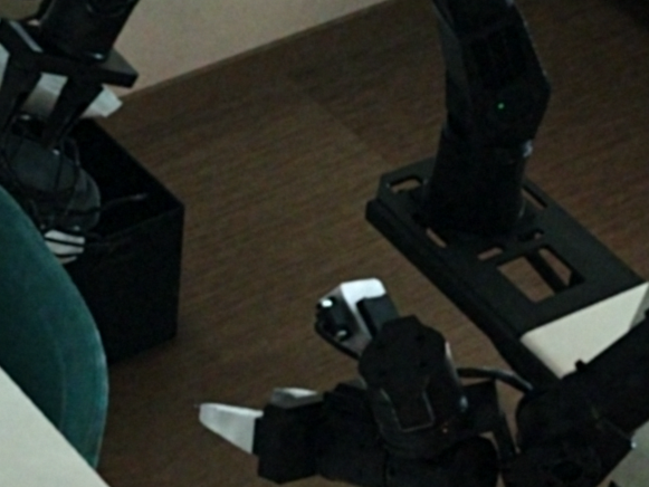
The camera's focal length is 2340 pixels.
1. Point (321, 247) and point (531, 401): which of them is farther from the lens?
Point (321, 247)
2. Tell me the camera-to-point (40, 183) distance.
~2.77 m
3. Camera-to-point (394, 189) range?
~3.25 m
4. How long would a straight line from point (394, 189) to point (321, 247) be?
~0.17 m
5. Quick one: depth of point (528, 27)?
~3.59 m
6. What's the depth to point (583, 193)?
~3.28 m
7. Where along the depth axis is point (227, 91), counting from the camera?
~3.38 m
